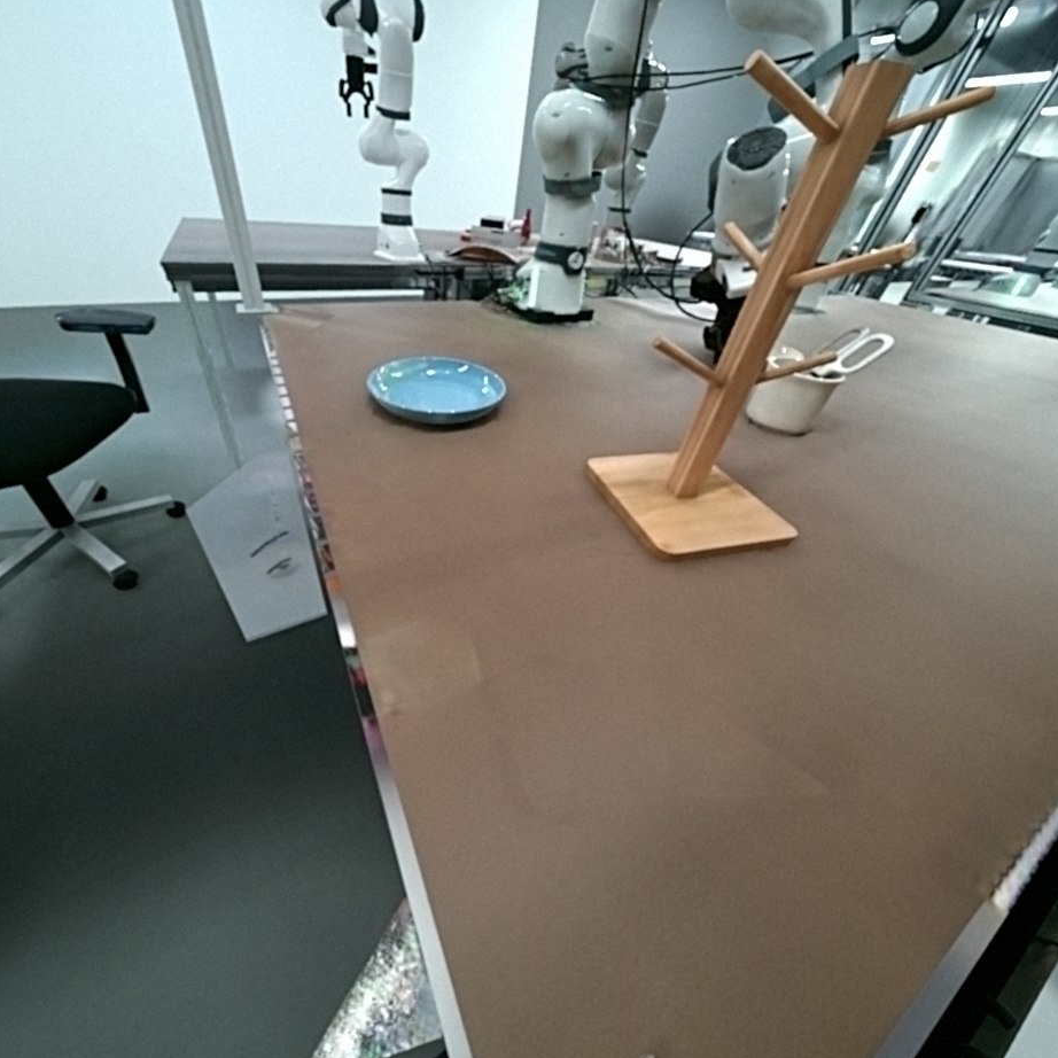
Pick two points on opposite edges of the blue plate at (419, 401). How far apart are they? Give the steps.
Real span ~ 19.3 cm
Edges: (369, 390), (504, 390)
Span in the image = 504 - 369 = 135 px
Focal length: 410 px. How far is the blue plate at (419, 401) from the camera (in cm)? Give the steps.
Distance = focal length * real span / span in the image = 410 * 19.3 / 135 = 58.6 cm
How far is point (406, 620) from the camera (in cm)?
30.7
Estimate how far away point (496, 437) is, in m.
0.539
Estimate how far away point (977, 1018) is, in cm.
24.7
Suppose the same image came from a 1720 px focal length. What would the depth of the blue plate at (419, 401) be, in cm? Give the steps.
Distance = focal length * real span / span in the image = 1720 * 19.3 / 135 = 245.9 cm
